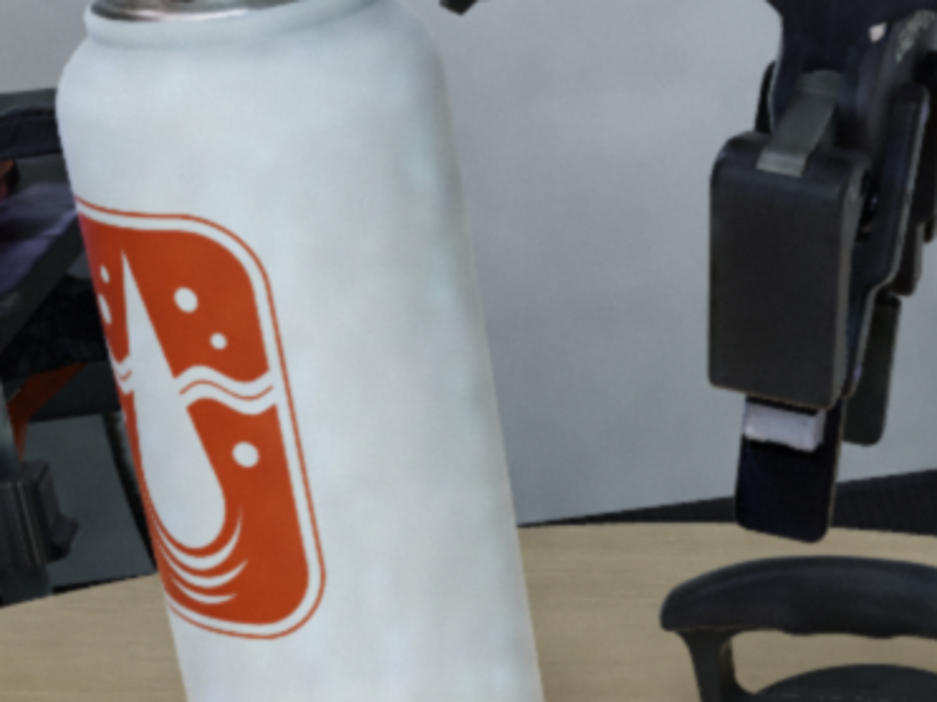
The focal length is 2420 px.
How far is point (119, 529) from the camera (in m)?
2.368
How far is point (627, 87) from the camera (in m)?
2.213
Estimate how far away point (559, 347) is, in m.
2.311
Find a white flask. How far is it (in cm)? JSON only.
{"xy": [306, 314], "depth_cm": 54.3}
